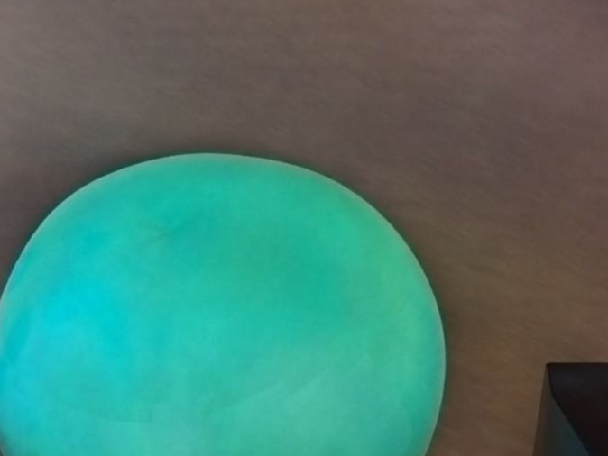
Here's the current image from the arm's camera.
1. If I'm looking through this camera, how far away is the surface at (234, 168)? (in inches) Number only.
3.3
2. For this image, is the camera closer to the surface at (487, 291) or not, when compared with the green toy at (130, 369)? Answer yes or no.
no
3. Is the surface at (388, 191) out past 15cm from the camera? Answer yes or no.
no
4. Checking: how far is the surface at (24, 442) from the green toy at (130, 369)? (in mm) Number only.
13
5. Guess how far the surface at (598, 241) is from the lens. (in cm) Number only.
11.1
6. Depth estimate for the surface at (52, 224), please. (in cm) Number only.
8.4
